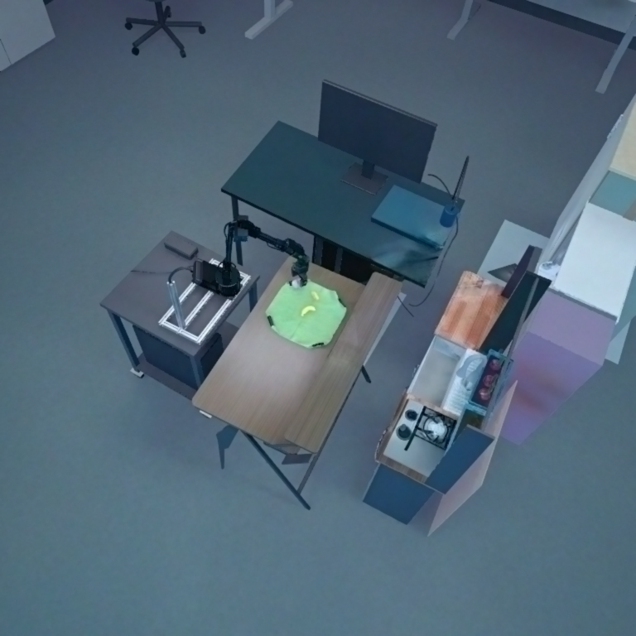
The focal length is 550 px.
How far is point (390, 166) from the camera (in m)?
2.62
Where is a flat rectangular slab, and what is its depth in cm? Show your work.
Position in the image: (429, 232)
Edge pixels: (381, 202), (450, 233)
Size in the image = sqrt((450 - 381)^2 + (233 - 202)^2) = 76 px
Physical size: about 36.1 cm
Distance = focal length * physical size / size in the image = 550 * 36.1 / 76 = 261.2 cm
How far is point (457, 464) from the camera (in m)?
1.78
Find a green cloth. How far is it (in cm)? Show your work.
Position in the image: (306, 329)
Edge pixels: (275, 296), (336, 327)
Size in the image = sqrt((336 - 275)^2 + (327 - 296)^2) = 68 px
Physical size: about 28.7 cm
Distance = focal length * physical size / size in the image = 550 * 28.7 / 68 = 232.1 cm
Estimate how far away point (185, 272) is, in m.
2.35
